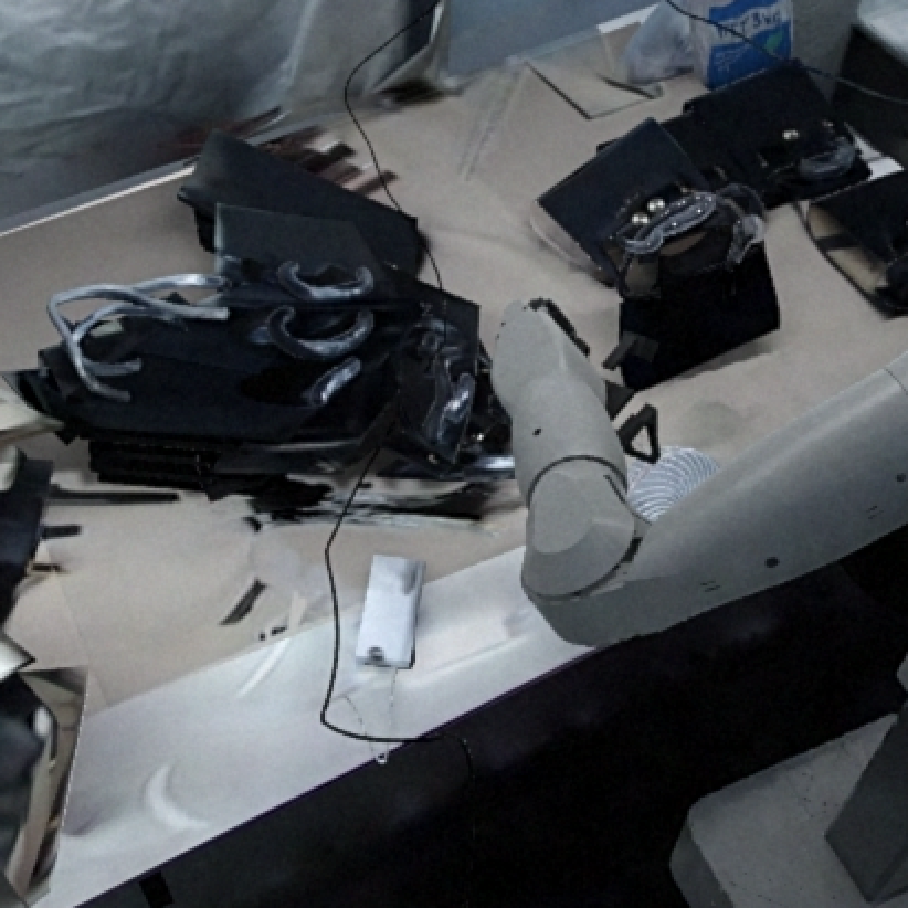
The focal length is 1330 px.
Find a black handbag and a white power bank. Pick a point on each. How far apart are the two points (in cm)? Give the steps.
Black handbag: pixel (672, 294), depth ≈ 194.0 cm
White power bank: pixel (378, 650), depth ≈ 169.6 cm
Difference in the image plane ≈ 64.6 cm
Depth difference = 194.0 − 169.6 = 24.4 cm
Straight-line distance = √(difference in the image plane² + depth difference²) = √(64.6² + 24.4²) = 69.1 cm
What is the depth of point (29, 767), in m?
1.50
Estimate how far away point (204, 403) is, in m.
1.77
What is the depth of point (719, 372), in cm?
200.5
